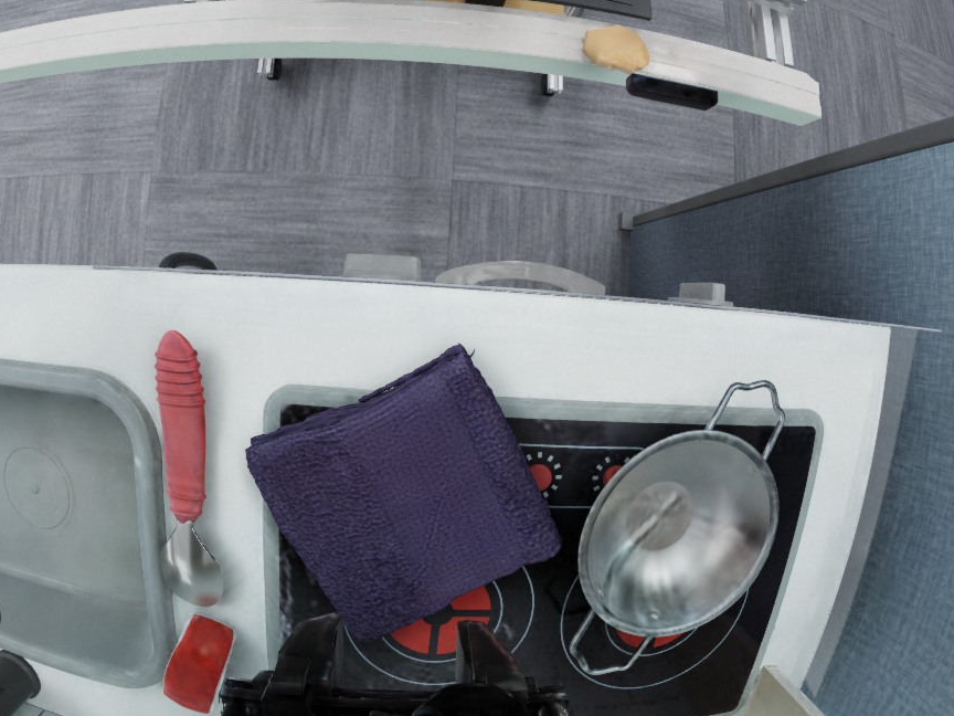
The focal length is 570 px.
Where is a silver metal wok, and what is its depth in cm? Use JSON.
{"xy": [702, 546], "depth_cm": 23.7}
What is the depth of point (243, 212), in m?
0.87
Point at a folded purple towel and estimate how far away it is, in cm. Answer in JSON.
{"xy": [443, 526], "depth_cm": 22.2}
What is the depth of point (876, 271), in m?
0.33
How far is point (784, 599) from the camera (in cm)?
24.9
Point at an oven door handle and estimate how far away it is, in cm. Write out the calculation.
Pixel: (576, 283)
Endpoints: (450, 269), (595, 280)
Size in pixels = √((595 − 450)² + (280 − 269)²) = 145 px
Real size ≈ 10.3 cm
Depth = focal length × real size / size in pixels = 570 × 10.3 / 145 = 40.5 cm
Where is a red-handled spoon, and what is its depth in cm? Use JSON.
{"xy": [188, 491], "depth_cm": 23.5}
